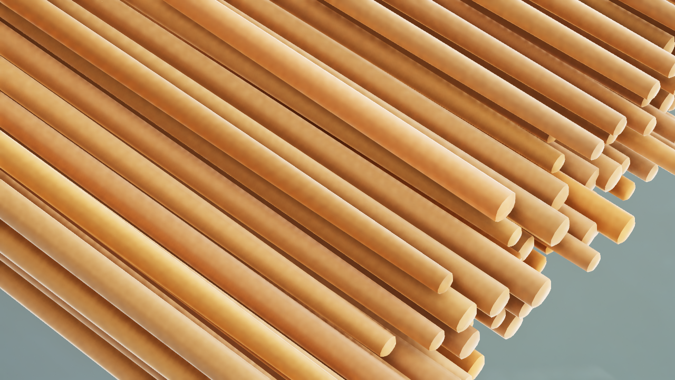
Is the spot at pixel 623,110 less than 10 cm away from where the picture was taken?
no
Between the spot at pixel 377,33 and the spot at pixel 20,225, which is nearer the lens?
the spot at pixel 20,225
Compute the depth of the spot at pixel 650,73 in camera coordinates. In cm, please.
35.5 cm
Please give distance of the chopstick located at 127,74 from the spot at pixel 20,225. In cm, please.
4.8 cm
Where along the depth axis is the chopstick located at 127,74, counting from the camera? In cm, please.
33.6 cm
How far into the scene is the spot at pixel 321,150, counting from the camera? In cm, please.
33.3 cm
